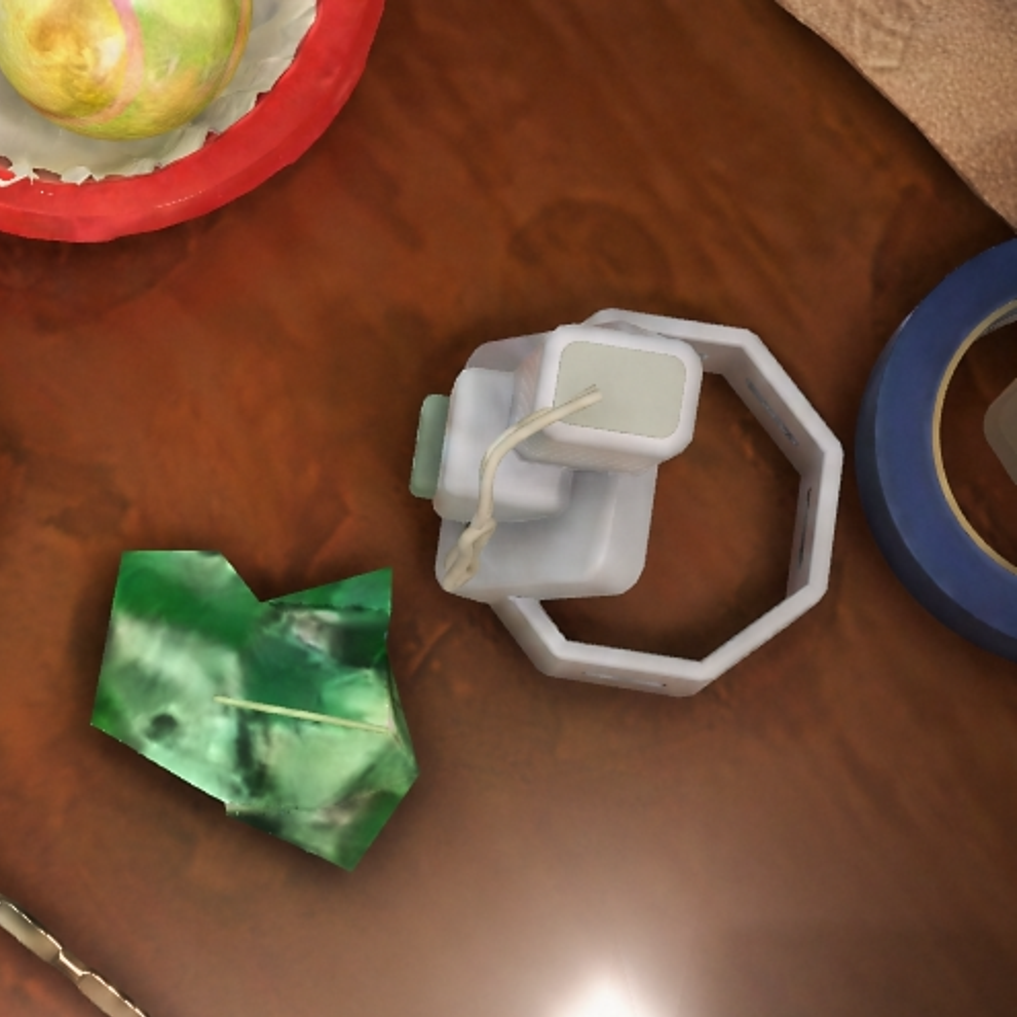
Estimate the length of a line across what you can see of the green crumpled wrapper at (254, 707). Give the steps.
Physical size ≈ 7.5 cm
Opposite edges: (96, 693), (406, 722)
Size in pixels = √((406 - 96)² + (722 - 693)²) = 311 px
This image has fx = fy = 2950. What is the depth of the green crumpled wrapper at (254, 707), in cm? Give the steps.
Depth = focal length × physical size / size in pixels = 2950 × 7.5 / 311 = 71.1 cm
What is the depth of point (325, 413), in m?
0.745
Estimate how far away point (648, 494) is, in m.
0.686
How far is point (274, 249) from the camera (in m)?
0.752
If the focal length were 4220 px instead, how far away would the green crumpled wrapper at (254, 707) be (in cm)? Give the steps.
Depth = focal length × physical size / size in pixels = 4220 × 7.5 / 311 = 101.8 cm
